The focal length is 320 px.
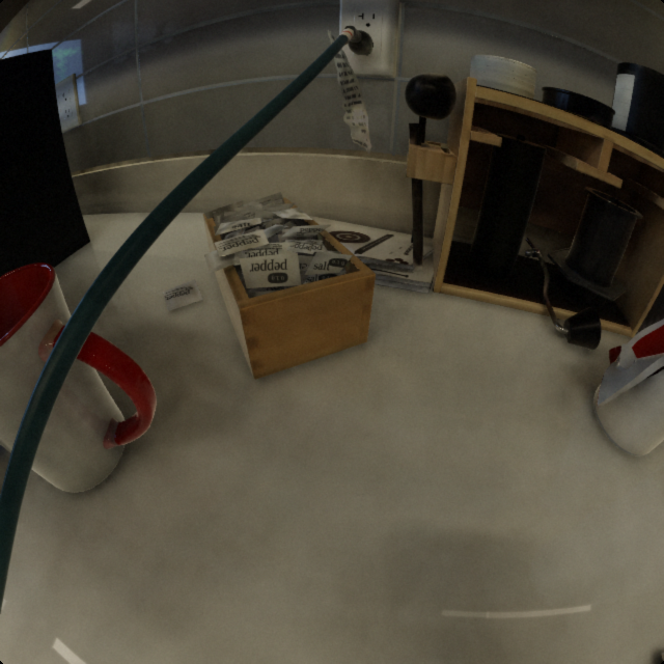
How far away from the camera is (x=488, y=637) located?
0.298ft

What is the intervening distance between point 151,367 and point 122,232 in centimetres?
34.1

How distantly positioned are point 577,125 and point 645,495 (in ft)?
0.925

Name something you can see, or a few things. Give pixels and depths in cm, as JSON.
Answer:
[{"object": "cable", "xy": [87, 313], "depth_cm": 7.7}]

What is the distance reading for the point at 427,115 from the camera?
206 millimetres

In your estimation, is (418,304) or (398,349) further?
(418,304)

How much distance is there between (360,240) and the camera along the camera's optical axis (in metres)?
0.338

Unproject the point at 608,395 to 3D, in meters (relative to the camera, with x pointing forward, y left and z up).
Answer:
(0.146, -0.172, -0.040)

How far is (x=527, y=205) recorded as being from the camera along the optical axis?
0.814ft

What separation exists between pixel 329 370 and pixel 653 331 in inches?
10.30

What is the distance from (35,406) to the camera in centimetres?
6.4

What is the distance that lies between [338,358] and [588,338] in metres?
0.228

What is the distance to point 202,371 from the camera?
219mm

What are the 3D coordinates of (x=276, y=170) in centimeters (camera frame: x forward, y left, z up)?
(39.1, 7.5, 21.7)

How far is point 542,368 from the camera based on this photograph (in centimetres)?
22.5

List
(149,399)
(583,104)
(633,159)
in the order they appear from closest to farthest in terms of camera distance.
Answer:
(149,399)
(583,104)
(633,159)

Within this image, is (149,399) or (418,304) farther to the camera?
(418,304)

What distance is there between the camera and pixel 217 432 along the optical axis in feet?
0.600
